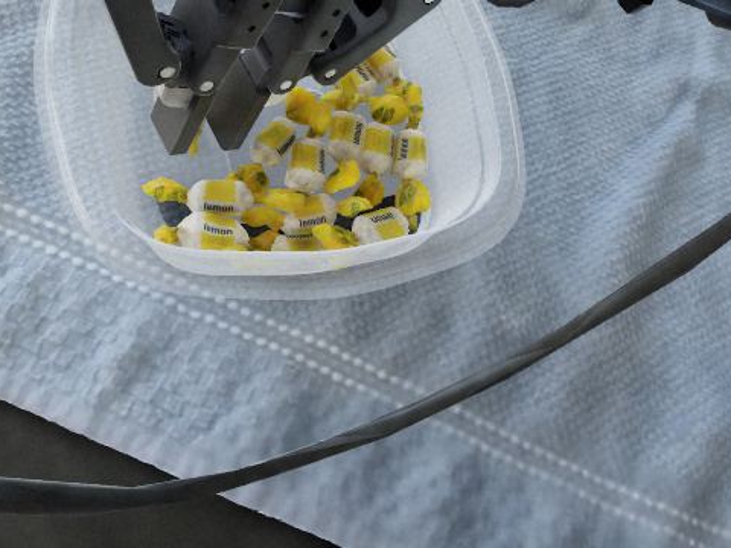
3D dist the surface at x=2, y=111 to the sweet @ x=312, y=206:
0.130 meters
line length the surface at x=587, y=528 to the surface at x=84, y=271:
0.222 meters
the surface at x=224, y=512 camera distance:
0.220 meters
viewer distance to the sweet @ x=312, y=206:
0.252 meters
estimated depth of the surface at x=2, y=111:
0.244 meters
